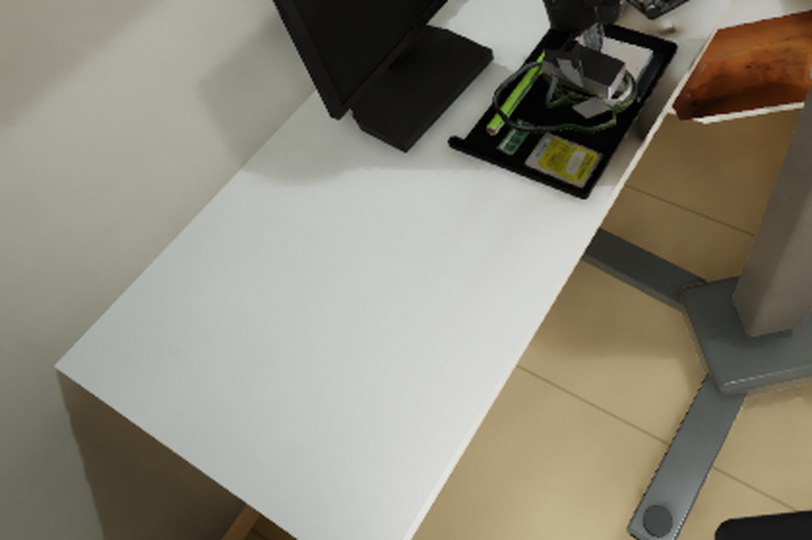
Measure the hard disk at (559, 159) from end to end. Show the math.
Real size ≈ 9.5 cm
Endpoints: (535, 149), (592, 172)
Size in pixels = √((592 - 535)² + (172 - 149)²) = 61 px
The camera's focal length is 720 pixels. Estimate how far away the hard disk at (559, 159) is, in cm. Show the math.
Depth = focal length · real size / size in pixels = 720 · 9.5 / 61 = 112.1 cm
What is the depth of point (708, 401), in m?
1.497
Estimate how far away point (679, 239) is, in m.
1.875
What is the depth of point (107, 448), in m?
1.103
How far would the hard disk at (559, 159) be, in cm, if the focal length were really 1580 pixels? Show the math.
Depth = focal length · real size / size in pixels = 1580 · 9.5 / 61 = 246.1 cm
